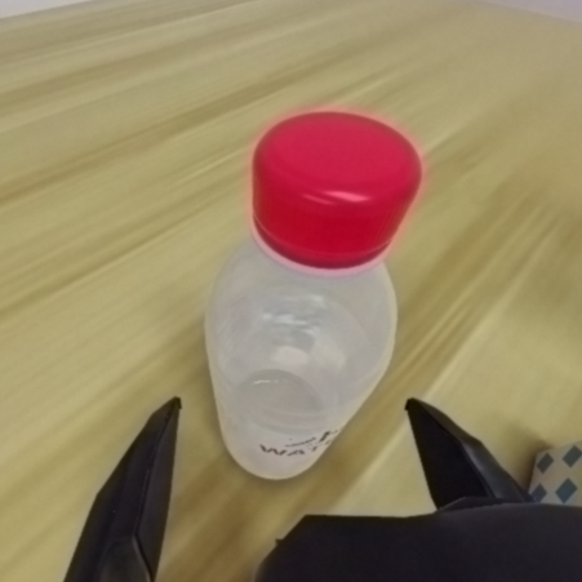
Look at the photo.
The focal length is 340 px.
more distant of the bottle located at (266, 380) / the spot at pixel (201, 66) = spot at pixel (201, 66)
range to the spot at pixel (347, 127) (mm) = 68
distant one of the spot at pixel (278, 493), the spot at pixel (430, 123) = spot at pixel (430, 123)
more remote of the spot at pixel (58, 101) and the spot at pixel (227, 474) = spot at pixel (58, 101)
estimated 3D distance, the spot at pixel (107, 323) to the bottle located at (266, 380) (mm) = 183
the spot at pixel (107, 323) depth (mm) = 219
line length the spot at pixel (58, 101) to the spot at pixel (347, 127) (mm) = 505
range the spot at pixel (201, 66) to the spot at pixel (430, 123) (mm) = 332
